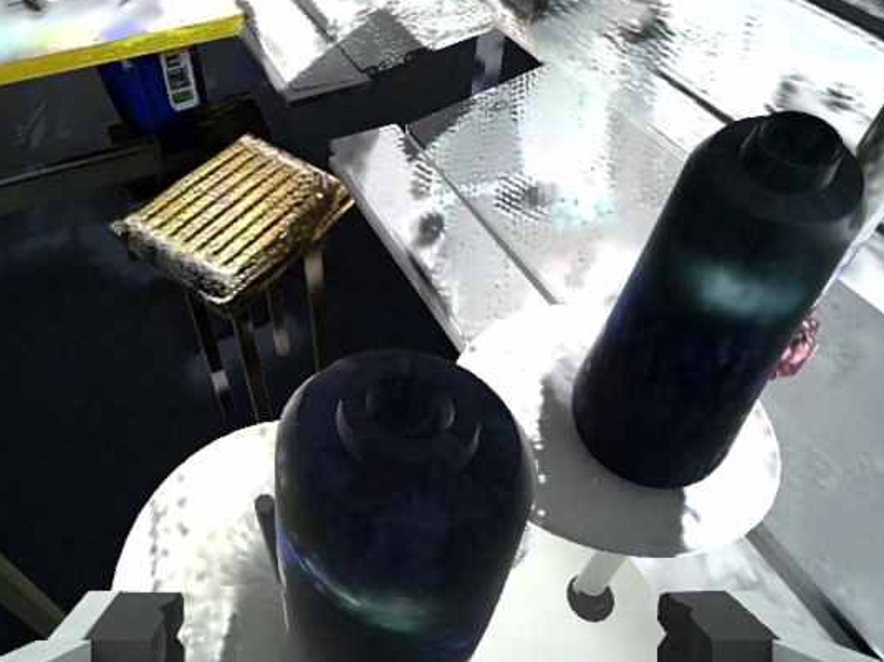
Question: According to the camera on the gripper, do we move up or down to point at the spot at (868, 143)?
Answer: Up

Question: How far off is the spot at (287, 432) from the hand's fingertips?
Answer: 42 mm

Question: For the fingers to point straight at the spot at (681, 184), how much horizontal and vertical travel is needed?
Answer: Right 80 mm; up 83 mm

Question: In this picture, the spot at (868, 143) is left of the gripper or right?
Answer: Right

Question: Along the approach direction, how far is the spot at (681, 184) past the fingertips?
Answer: 80 mm

Question: After going 100 mm forward, am I still short of the spot at (868, 143)?
Answer: Yes

